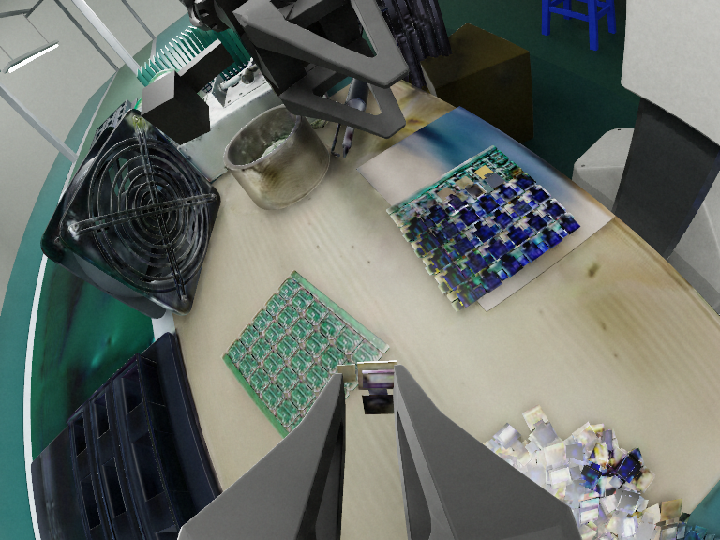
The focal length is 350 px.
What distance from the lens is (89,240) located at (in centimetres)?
22.5

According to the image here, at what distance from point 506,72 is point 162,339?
1.14m

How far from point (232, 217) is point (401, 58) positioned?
11.56 inches

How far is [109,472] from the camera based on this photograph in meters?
0.24

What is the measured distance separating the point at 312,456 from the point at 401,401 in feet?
0.10

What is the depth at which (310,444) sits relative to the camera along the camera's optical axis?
0.223 ft

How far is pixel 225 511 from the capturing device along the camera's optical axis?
0.05 m

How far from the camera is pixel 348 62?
13.6 centimetres

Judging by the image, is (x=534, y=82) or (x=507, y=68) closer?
(x=507, y=68)

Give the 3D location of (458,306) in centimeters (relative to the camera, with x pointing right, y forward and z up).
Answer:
(6.6, 22.8, -2.4)

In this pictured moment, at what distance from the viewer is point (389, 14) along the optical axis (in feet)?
2.91

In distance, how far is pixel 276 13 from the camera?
0.13 metres

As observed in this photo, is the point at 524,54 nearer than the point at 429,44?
Yes

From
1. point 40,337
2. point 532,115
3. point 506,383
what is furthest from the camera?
point 532,115

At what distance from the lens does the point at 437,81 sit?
94.2cm

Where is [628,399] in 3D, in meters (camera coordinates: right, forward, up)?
(0.163, 0.160, -0.079)

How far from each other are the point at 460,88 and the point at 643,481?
3.502 feet
